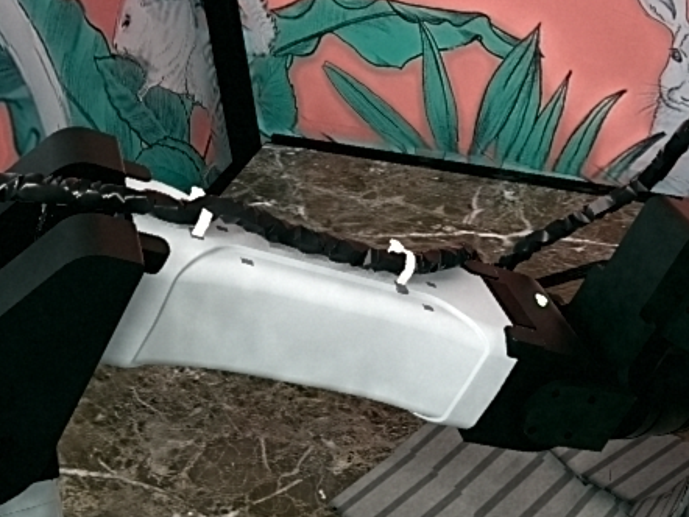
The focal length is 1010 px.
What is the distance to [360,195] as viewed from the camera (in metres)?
1.14

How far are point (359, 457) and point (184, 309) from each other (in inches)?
19.59

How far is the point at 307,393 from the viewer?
913 millimetres

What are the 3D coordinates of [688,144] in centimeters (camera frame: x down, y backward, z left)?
(-5.5, -47.0, -16.5)

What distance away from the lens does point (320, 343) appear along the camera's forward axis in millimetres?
417

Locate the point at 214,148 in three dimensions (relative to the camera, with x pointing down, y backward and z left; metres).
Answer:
(-0.139, -1.259, 0.161)

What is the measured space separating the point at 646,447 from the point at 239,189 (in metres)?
0.56

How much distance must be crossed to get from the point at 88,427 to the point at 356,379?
537 millimetres

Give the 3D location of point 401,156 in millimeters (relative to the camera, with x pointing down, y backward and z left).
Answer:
(-125, -1210, -69)

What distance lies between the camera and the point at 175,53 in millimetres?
1137

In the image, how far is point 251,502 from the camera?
831mm

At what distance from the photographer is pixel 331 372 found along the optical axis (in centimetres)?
42.9

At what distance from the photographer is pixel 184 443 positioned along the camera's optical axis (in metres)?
0.89

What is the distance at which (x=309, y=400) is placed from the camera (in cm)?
90.6

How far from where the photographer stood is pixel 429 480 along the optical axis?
81.4 centimetres
